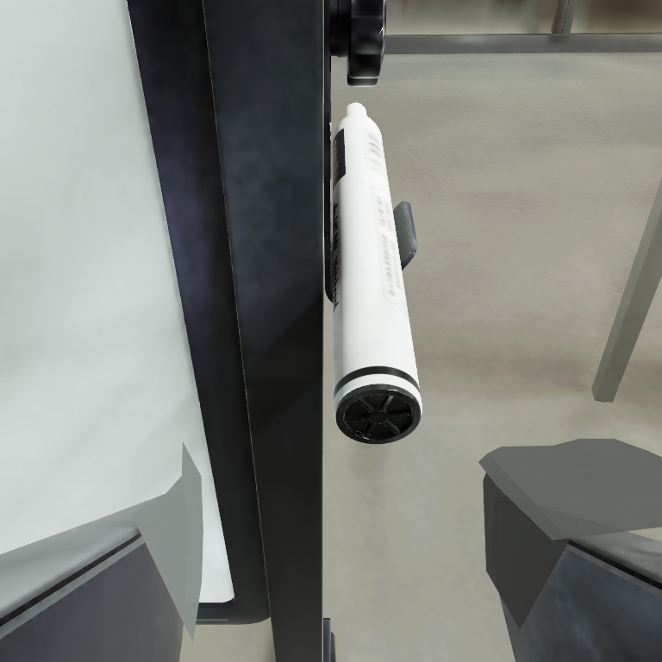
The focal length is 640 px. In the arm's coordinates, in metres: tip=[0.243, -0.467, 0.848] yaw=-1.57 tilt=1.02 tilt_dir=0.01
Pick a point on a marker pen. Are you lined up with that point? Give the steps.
Marker pen: pixel (359, 360)
Where the gripper would land if lowered straight down: below the image
Error right in the image ~ 0.004 m
Error up in the image ~ 0.035 m
Image right, in the arm's axes = (cos(yaw), sin(yaw)) = (cos(-1.57), sin(-1.57)) = (0.001, -1.000)
Image up, in the arm's axes = (-sin(yaw), cos(yaw)) = (1.000, 0.001)
Move = error right * image right + error up * image up = 0.004 * (0.001, -1.000) + 0.035 * (1.000, 0.001) = (0.035, -0.004) m
Goal = tip + move = (0.243, -0.467) + (0.035, -0.004) = (0.278, -0.471) m
Distance to move = sqrt(0.035**2 + (-0.004)**2) = 0.035 m
Lined up (within 0.02 m)? 0.035 >= 0.02, so no
